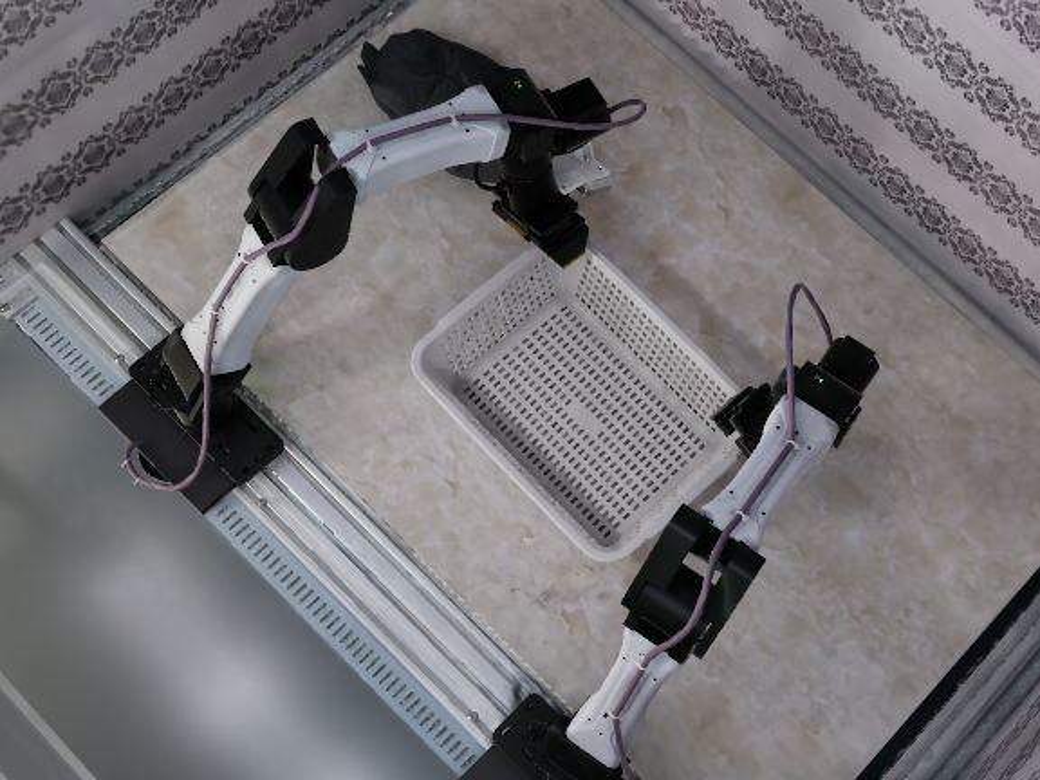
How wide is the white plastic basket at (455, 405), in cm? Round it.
36 centimeters
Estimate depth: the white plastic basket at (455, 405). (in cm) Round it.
159 centimeters
